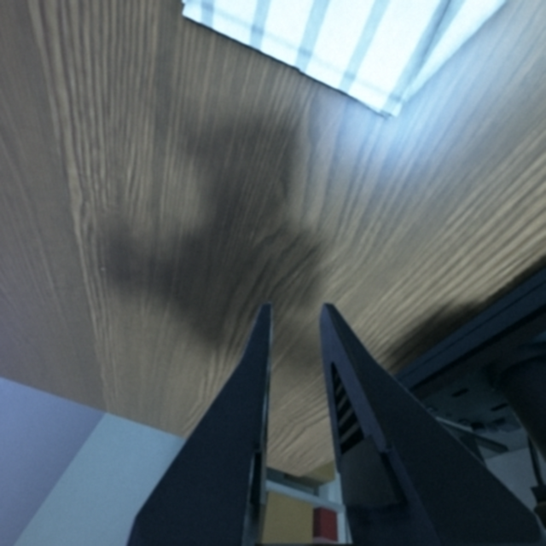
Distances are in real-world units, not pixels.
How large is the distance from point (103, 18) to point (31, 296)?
0.318 meters

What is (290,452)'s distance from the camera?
0.462 metres

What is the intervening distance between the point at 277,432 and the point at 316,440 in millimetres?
68

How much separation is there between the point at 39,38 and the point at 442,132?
0.246m

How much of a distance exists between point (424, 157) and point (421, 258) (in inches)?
2.92

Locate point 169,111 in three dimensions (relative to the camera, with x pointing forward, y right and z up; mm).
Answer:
(153, -67, 105)

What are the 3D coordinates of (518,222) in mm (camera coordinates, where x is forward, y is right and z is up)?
(157, 164, 34)

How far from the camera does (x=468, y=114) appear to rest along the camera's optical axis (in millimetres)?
130

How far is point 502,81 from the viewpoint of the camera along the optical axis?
0.395 ft

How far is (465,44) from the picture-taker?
115mm

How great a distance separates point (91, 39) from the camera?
13.8 cm

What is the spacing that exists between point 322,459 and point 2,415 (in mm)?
1028

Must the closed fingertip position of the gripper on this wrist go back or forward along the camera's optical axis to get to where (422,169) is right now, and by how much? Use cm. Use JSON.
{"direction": "forward", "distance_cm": 3.8}

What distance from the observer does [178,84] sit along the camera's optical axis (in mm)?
144

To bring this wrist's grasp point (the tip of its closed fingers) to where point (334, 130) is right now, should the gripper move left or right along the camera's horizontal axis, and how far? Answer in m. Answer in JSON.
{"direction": "right", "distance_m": 0.027}

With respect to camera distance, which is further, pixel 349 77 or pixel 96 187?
pixel 96 187

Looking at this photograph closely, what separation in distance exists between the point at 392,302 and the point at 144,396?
0.439 metres

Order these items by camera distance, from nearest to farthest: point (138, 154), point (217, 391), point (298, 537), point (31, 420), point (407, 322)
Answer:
point (138, 154) < point (407, 322) < point (217, 391) < point (31, 420) < point (298, 537)

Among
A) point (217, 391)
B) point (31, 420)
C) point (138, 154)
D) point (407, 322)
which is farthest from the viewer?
point (31, 420)

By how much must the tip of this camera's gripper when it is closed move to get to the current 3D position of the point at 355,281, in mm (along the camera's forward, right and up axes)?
(95, 61, 11)

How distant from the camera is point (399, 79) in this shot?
0.120 metres

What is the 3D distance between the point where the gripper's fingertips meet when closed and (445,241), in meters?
0.138

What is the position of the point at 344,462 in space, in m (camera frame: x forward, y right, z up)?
(0.081, 0.025, -0.065)

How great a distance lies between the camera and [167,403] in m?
0.422

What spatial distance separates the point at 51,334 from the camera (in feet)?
1.135

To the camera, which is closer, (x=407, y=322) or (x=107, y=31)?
(x=107, y=31)

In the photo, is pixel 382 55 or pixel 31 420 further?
pixel 31 420
